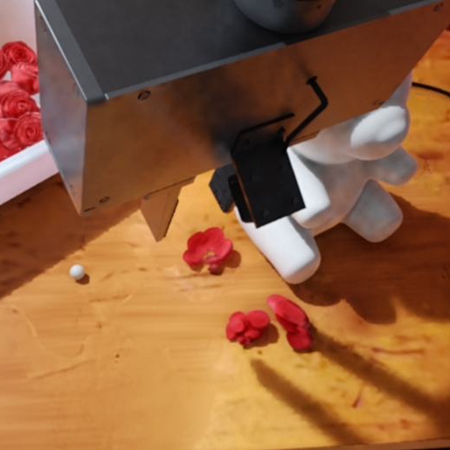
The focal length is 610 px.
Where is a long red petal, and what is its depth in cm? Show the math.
Position in the image: (285, 312)
Edges: (279, 295), (308, 348)
Size in pixels = √((308 - 279)² + (348 - 295)²) = 60 px
Actual size ≈ 4.5 cm
Distance from the camera = focal length × actual size / size in pixels = 610 × 4.5 / 60 = 45.8 cm
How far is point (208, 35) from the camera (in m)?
0.200
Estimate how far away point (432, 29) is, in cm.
25.3
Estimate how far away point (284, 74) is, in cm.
22.4
